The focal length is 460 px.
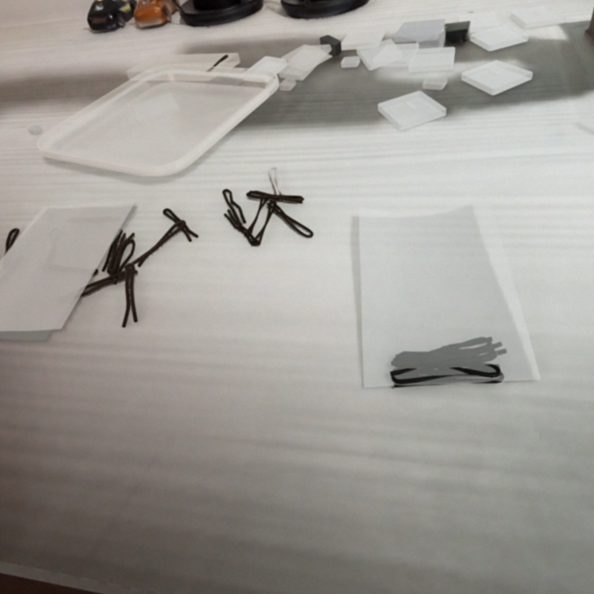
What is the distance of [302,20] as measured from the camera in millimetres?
478

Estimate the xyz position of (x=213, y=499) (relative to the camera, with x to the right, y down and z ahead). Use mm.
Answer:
(-27, 66, 154)

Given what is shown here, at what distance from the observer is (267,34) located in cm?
46.6

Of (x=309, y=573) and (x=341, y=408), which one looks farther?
(x=341, y=408)

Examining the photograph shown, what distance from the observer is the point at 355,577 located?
13.0 centimetres

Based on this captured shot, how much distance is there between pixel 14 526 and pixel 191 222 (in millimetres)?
159

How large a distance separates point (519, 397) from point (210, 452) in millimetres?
109

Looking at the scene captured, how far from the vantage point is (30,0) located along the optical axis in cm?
64.4

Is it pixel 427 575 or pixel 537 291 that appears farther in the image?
pixel 537 291

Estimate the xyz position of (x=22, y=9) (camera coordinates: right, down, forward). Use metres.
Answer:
(-0.374, -0.395, 0.656)

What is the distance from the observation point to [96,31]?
584mm

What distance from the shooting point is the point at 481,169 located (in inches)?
9.72

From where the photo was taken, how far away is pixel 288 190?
26.7cm

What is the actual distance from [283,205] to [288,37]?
27.8 centimetres

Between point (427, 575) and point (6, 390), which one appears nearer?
point (427, 575)

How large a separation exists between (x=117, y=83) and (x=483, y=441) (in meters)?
0.446

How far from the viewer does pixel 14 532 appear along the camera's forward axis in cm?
16.1
